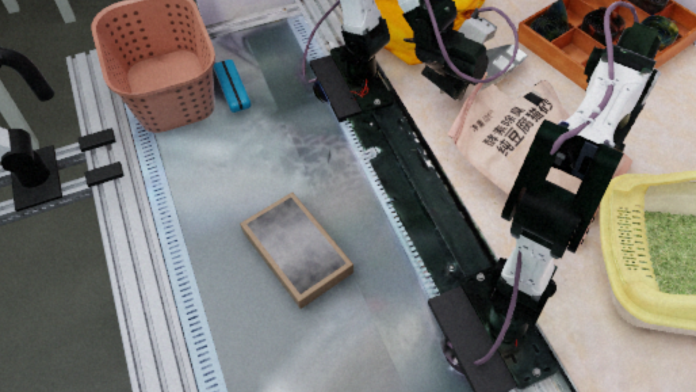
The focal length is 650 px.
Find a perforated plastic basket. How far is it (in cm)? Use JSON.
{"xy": [156, 49], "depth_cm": 141.6}
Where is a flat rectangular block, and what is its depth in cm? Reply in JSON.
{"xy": [282, 228], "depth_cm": 113.3}
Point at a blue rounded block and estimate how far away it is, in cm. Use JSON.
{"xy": [228, 86], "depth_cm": 134.6}
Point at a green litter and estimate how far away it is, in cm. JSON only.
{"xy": [673, 220], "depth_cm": 118.3}
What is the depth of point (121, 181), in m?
1.221
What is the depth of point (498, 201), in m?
1.213
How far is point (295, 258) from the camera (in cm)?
109.8
